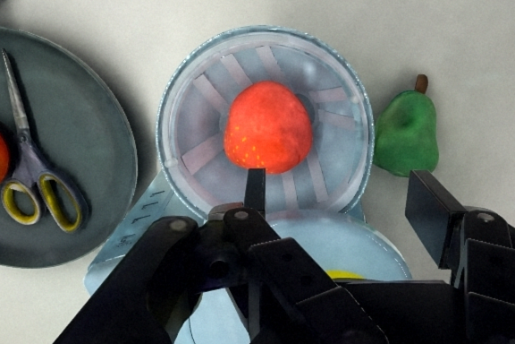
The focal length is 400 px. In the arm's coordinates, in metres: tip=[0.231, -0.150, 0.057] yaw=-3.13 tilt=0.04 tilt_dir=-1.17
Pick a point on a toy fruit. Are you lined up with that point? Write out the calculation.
Toy fruit: pixel (274, 121)
Going straight down, the gripper lands at: (313, 132)
Error right in the picture ≈ -0.026 m
Error up in the picture ≈ 0.017 m
Picture right, in the arm's axes = (cos(yaw), sin(yaw)) = (cos(-3.13), sin(-3.13)) = (-1.000, -0.012)
Picture up, in the arm's axes = (-sin(yaw), cos(yaw)) = (0.012, -1.000)
Move = error right × picture right + error up × picture up = -0.026 × (-1.000, -0.012) + 0.017 × (0.012, -1.000) = (0.026, -0.017) m
Goal = tip + move = (0.231, -0.150) + (0.026, -0.017) = (0.257, -0.167) m
Distance to move = √(0.026² + (-0.017)²) = 0.031 m
Lined up (within 0.02 m)? 0.031 ≥ 0.02, so no
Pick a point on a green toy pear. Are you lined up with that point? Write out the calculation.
Green toy pear: pixel (392, 152)
Going straight down, the gripper lands at: (313, 132)
Error right in the picture ≈ 0.080 m
Error up in the picture ≈ -0.042 m
Picture right, in the arm's axes = (cos(yaw), sin(yaw)) = (cos(-3.13), sin(-3.13)) = (-1.000, -0.012)
Picture up, in the arm's axes = (-sin(yaw), cos(yaw)) = (0.012, -1.000)
Move = error right × picture right + error up × picture up = 0.080 × (-1.000, -0.012) + (-0.042) × (0.012, -1.000) = (-0.081, 0.041) m
Goal = tip + move = (0.231, -0.150) + (-0.081, 0.041) = (0.150, -0.109) m
Distance to move = √((-0.081)² + 0.041²) = 0.091 m
Lined up (within 0.02 m)? 0.091 ≥ 0.02, so no
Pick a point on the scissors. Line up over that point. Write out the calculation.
Scissors: pixel (23, 150)
Going straight down, the gripper lands at: (313, 132)
Error right in the picture ≈ -0.278 m
Error up in the picture ≈ -0.061 m
Picture right, in the arm's axes = (cos(yaw), sin(yaw)) = (cos(-3.13), sin(-3.13)) = (-1.000, -0.012)
Picture up, in the arm's axes = (-sin(yaw), cos(yaw)) = (0.012, -1.000)
Move = error right × picture right + error up × picture up = -0.278 × (-1.000, -0.012) + (-0.061) × (0.012, -1.000) = (0.277, 0.064) m
Goal = tip + move = (0.231, -0.150) + (0.277, 0.064) = (0.508, -0.086) m
Distance to move = √(0.277² + 0.064²) = 0.284 m
Lined up before moving (within 0.02 m)? 0.284 ≥ 0.02, so no
